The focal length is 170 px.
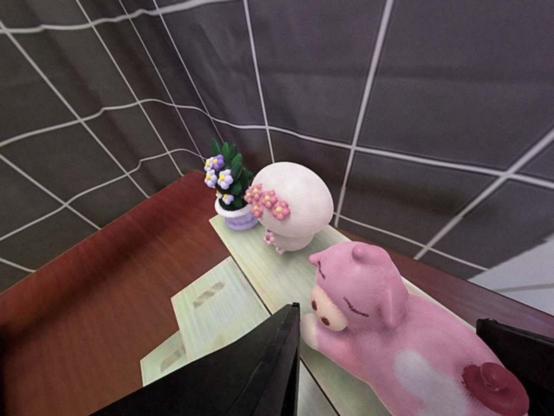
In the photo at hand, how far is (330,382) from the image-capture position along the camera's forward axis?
0.230 feet

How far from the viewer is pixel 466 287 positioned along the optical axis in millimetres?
228

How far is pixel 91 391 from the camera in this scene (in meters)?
0.209

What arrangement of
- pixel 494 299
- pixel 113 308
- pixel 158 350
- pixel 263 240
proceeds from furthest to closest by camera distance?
pixel 113 308
pixel 494 299
pixel 158 350
pixel 263 240

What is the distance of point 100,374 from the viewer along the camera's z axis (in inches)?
8.64

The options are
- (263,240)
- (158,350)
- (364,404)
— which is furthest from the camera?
(158,350)

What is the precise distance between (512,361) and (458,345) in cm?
1.6

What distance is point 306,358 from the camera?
0.076 m

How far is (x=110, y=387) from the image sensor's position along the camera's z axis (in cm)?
20.9

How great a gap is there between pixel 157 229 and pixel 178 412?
44.8 cm

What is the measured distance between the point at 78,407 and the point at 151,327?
92mm

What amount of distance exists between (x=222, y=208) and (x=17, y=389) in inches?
15.29

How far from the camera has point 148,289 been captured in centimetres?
29.0

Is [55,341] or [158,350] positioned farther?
[55,341]

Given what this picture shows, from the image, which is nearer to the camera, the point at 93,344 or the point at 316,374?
the point at 316,374

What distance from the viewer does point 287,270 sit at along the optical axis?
105 mm

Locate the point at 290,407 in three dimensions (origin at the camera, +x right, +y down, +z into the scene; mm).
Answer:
(4, 53, 46)

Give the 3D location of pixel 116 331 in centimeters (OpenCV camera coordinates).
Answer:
(-23.5, 18.1, 25.2)

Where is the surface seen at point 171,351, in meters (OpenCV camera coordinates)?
(-0.113, 0.153, 0.184)

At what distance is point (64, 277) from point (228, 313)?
1.361 feet

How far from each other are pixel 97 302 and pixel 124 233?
152mm

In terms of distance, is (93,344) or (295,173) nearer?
(295,173)

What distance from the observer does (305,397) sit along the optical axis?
10.8cm
